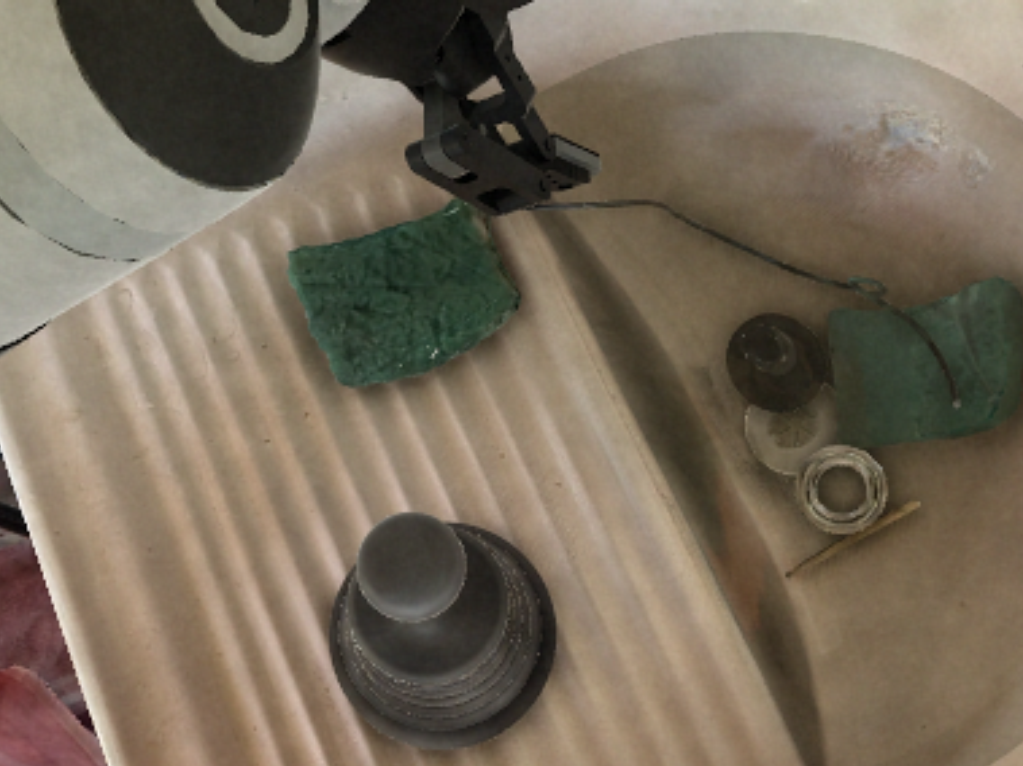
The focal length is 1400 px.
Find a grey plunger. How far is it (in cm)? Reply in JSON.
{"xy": [441, 672], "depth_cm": 58.8}
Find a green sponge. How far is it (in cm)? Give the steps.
Position in the image: (430, 287)
Edge pixels: (308, 327), (504, 266)
Apparent span = sqrt((504 - 308)^2 + (327 - 266)^2) = 205 px
Actual span: about 10.5 cm
Distance from the camera = focal length * actual span / apparent span = 1400 * 10.5 / 205 = 71.7 cm
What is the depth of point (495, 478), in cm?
70.4
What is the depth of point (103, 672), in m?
0.684
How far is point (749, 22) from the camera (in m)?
0.718
